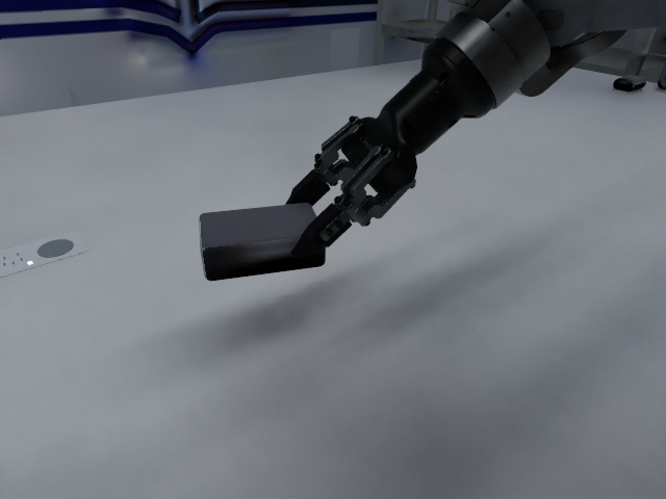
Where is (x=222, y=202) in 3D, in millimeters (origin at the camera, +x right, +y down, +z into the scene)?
(-154, -66, 641)

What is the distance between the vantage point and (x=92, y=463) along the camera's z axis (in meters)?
0.317

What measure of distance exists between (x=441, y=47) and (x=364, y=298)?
0.245 meters

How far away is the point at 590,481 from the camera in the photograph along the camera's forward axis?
316 millimetres

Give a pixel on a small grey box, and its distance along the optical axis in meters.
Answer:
(277, 228), 0.376 meters

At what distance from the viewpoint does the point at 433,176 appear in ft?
2.413

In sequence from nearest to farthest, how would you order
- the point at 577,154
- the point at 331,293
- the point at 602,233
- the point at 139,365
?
the point at 139,365 < the point at 331,293 < the point at 602,233 < the point at 577,154

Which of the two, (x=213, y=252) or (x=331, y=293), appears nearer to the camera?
(x=213, y=252)

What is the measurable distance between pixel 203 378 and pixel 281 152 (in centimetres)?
50.3

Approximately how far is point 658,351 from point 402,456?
0.889 feet

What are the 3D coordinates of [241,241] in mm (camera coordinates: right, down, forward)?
(-71, -6, 358)

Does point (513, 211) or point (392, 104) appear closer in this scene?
point (392, 104)

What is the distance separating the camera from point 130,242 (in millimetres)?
548

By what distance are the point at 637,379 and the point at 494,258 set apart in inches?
7.61

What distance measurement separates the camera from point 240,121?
0.936 meters

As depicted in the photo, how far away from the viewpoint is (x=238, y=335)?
0.424m

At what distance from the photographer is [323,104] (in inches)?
41.39

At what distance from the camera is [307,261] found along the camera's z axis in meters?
0.381
